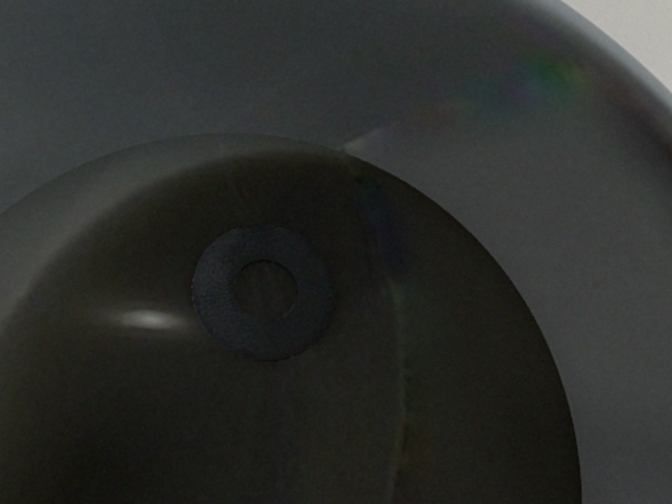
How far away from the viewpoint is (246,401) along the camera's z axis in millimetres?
196

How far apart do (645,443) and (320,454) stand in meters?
0.118

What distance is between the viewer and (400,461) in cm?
20.3

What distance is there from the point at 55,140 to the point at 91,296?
55 millimetres

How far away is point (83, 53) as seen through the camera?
0.183 m

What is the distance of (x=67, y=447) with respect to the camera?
174 millimetres

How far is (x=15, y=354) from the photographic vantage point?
180mm

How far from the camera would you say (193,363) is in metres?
0.195

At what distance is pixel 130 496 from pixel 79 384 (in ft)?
0.128

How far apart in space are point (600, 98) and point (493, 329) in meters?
0.096

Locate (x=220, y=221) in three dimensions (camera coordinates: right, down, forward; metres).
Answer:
(-0.044, -0.011, 0.219)

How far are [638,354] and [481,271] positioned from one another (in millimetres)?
67

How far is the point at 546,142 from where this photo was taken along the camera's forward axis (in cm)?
21.6

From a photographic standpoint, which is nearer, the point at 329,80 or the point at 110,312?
the point at 110,312

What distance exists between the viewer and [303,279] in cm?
21.7

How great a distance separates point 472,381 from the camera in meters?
0.224

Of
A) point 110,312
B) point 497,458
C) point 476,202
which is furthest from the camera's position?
point 476,202

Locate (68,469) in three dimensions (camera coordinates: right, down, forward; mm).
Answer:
(-82, 66, 172)

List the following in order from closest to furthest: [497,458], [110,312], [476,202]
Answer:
[110,312] < [497,458] < [476,202]

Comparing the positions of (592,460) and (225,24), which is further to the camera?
(592,460)

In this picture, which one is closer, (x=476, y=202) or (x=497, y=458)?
(x=497, y=458)

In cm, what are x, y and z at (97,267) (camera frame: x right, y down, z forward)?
(-8.3, 0.6, 19.8)

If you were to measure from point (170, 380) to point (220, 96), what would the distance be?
0.354 ft
